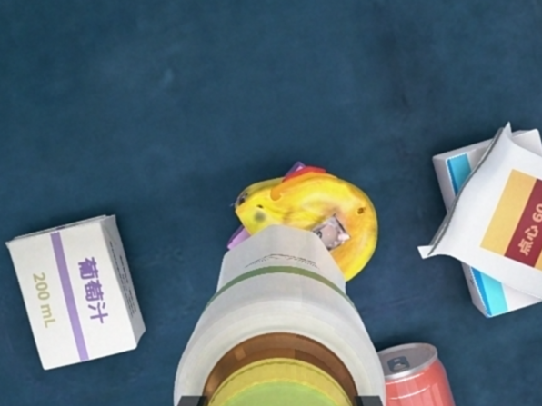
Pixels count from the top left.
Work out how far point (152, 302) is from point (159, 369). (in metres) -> Roughly 0.05 metres.
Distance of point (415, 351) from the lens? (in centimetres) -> Roughly 50 centimetres.
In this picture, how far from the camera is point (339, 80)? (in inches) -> Roughly 20 inches.
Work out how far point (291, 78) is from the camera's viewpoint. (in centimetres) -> Roughly 51 centimetres.
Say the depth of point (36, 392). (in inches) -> Roughly 21 inches.
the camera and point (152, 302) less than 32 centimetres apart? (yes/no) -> No.
